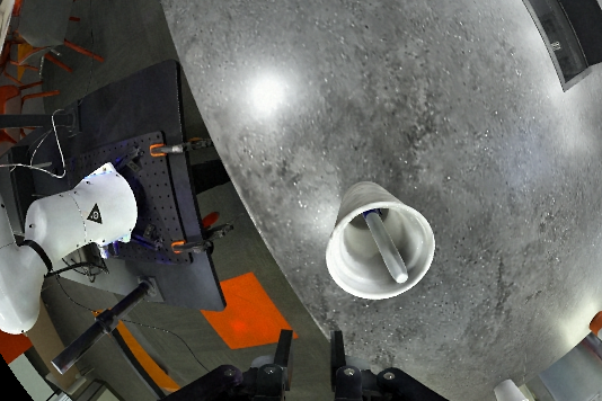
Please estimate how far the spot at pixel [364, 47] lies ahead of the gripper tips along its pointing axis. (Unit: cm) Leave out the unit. 16.1
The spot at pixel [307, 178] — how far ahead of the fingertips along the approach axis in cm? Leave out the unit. 19.9
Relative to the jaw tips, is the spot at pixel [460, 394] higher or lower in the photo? lower
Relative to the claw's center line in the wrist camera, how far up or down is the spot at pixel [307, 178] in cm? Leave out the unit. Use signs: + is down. -10.6
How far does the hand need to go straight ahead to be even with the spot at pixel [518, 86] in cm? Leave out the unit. 14.8
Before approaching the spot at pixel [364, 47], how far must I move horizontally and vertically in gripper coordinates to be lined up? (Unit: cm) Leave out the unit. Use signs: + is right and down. [6.5, -27.8]
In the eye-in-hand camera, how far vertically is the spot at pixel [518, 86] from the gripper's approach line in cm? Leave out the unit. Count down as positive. -24.2
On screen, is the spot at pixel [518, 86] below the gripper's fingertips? no
